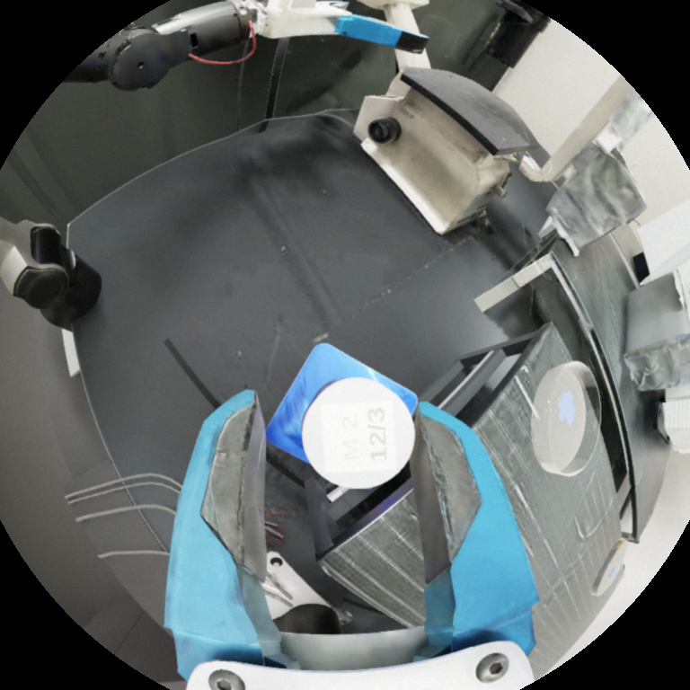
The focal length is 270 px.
The camera's distance to the beige microscope at (x=424, y=119) comes out to 26.4 centimeters.
Relative to the camera, the clear petri dish at (x=568, y=450) is deeper than point (x=255, y=575) by 10.4 centimeters.
Between point (x=203, y=343) and point (x=357, y=302), the one that comes first in depth is point (x=203, y=343).
In this image, the depth of point (x=602, y=444) is roughly 17.1 centimeters.
Point (x=134, y=202) lies at roughly 28.7 centimeters from the camera.
Between point (x=272, y=110) and point (x=244, y=332), the one that lies farther from the camera is point (x=272, y=110).
